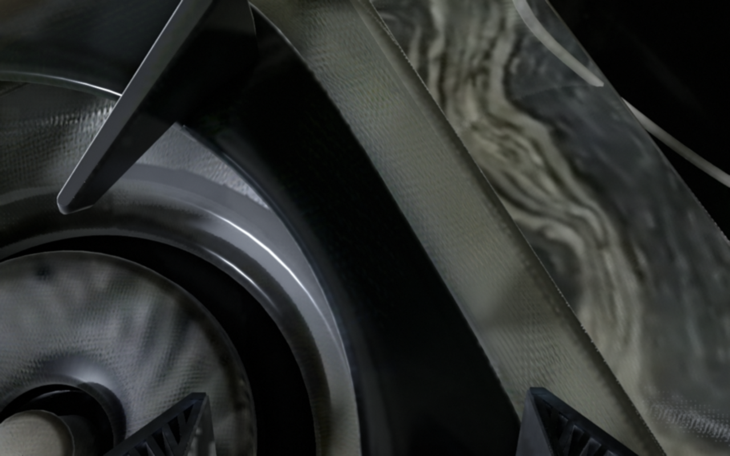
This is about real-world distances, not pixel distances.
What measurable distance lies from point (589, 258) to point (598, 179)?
0.047 m

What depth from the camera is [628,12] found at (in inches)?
17.54

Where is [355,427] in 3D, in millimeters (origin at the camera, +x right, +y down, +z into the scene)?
(-3, 54, 168)

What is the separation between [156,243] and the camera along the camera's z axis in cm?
19.7

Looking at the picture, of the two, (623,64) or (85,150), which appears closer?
(85,150)

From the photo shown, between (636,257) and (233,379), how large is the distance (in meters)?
0.258

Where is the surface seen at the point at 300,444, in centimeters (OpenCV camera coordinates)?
(-1.9, 6.4, 18.1)

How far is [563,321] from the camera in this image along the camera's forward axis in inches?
6.73

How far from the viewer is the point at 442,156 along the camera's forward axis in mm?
183

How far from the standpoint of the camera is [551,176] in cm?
35.3

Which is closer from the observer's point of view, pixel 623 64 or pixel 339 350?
pixel 339 350

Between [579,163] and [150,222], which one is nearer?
[150,222]

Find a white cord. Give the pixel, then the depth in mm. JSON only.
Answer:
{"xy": [539, 33], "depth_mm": 329}

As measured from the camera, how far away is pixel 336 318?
12.2 centimetres

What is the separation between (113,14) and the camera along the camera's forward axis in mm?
144

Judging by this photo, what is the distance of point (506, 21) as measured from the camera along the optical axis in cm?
37.9

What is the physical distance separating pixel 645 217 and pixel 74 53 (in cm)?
30.8

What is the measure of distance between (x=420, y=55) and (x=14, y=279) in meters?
0.270
